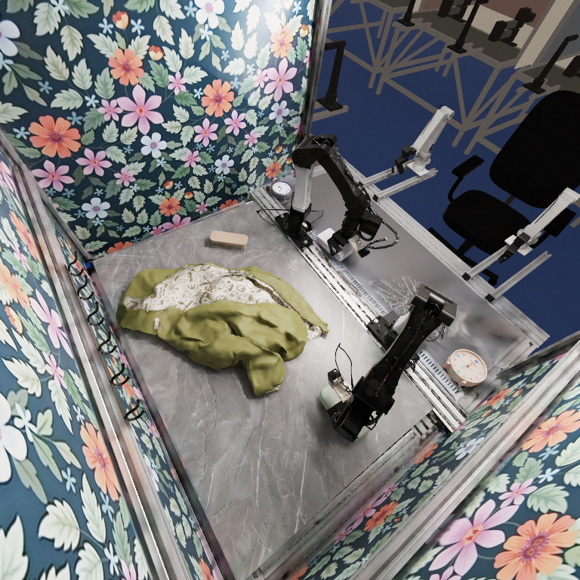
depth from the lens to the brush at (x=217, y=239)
approximately 1.240m

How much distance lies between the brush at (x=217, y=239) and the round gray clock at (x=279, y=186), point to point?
approximately 0.426m

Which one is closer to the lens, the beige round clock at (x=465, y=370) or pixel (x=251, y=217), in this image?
the beige round clock at (x=465, y=370)

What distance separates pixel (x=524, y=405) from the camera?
approximately 0.616m

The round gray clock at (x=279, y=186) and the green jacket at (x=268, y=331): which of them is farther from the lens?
the round gray clock

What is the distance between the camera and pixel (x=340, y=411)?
approximately 0.829m

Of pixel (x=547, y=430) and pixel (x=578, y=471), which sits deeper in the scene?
pixel (x=547, y=430)

